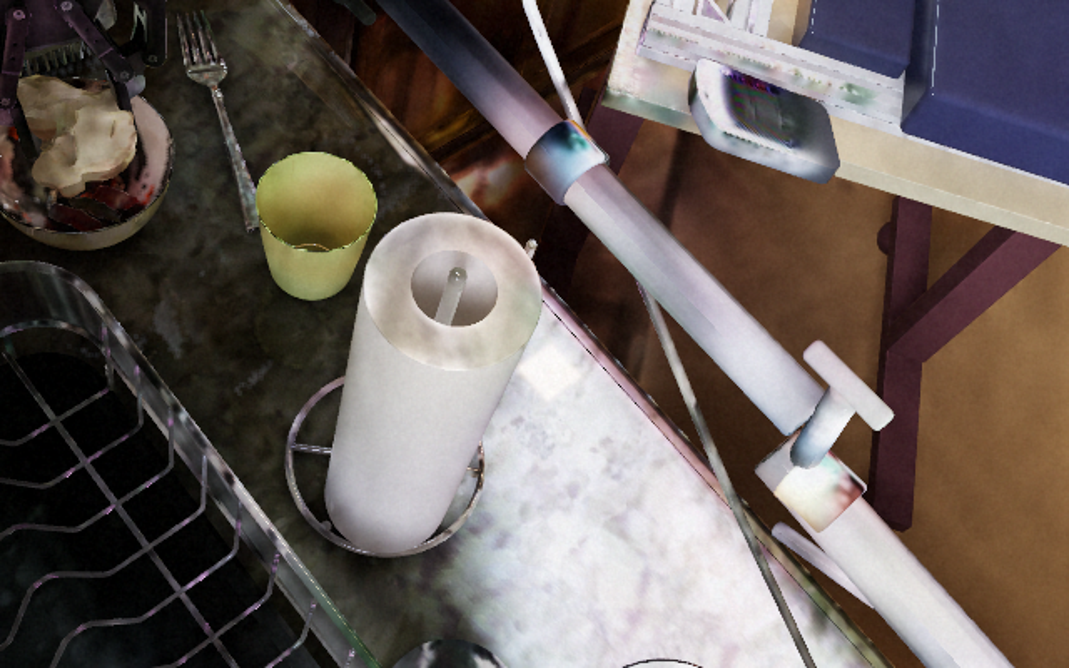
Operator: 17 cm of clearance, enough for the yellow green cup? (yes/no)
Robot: yes
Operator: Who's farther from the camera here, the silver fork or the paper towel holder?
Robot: the silver fork
